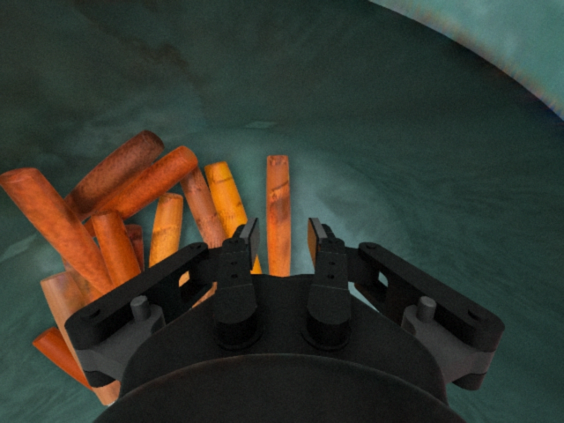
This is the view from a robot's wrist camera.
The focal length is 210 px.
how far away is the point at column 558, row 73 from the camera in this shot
It's roughly 76 mm from the lens.

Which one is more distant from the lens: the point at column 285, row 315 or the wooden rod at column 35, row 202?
The wooden rod at column 35, row 202 sits farther back.

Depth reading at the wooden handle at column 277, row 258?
Roughly 240 mm.

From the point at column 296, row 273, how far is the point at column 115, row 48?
The distance is about 255 mm.

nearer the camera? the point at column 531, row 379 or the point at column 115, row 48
The point at column 115, row 48 is in front.

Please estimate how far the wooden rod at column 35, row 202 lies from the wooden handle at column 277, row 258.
Just about 211 mm.

